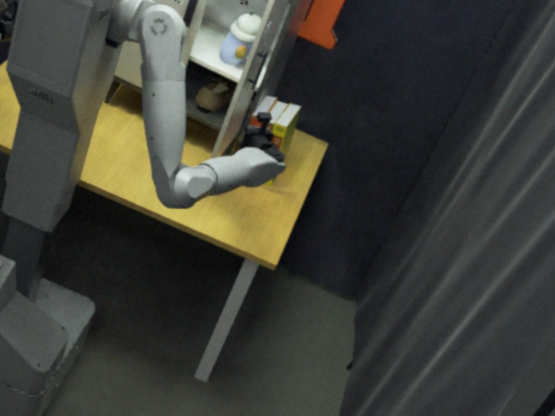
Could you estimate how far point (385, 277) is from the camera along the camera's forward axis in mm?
3895

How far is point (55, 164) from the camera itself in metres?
2.75

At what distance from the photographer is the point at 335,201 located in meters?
3.96

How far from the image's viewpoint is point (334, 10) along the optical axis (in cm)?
348.2

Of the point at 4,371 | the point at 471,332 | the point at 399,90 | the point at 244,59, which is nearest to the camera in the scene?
the point at 471,332

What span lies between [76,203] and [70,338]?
40.77 inches

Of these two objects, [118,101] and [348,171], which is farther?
[348,171]

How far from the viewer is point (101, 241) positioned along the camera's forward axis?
13.096 feet

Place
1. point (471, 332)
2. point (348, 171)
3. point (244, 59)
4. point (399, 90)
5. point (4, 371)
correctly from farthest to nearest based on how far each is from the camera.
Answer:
point (348, 171) > point (399, 90) > point (244, 59) > point (4, 371) > point (471, 332)

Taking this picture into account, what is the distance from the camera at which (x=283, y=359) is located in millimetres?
3827

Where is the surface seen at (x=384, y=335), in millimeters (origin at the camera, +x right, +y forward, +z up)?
(387, 3448, -462)

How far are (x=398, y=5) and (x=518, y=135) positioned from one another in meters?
0.88

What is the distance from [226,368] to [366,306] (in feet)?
2.24

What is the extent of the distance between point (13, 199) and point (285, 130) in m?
0.95

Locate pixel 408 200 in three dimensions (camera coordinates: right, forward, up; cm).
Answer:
(53.5, 387.3, 3.0)

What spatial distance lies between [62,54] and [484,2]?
5.440 ft

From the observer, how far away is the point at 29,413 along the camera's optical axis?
9.945ft

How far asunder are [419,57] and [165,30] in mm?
1332

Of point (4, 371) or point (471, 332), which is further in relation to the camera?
point (4, 371)

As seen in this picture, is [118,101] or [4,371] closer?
[4,371]

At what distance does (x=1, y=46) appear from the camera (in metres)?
3.93

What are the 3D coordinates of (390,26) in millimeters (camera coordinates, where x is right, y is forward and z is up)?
(417, 3485, 668)

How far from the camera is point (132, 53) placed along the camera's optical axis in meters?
3.29
